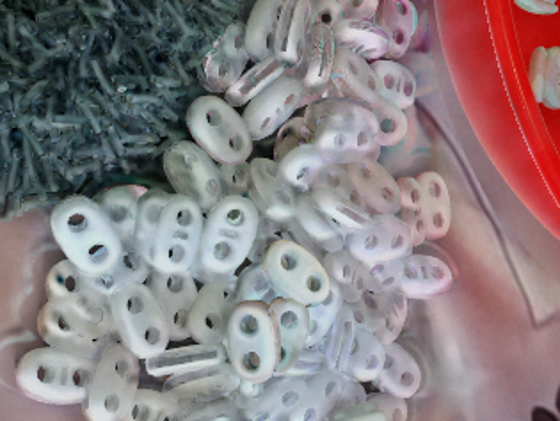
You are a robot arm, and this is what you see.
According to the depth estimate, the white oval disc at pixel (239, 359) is 32.2 centimetres from the camera.
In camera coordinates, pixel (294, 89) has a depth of 34.3 centimetres.
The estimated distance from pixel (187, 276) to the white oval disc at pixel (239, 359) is 2.9 centimetres.
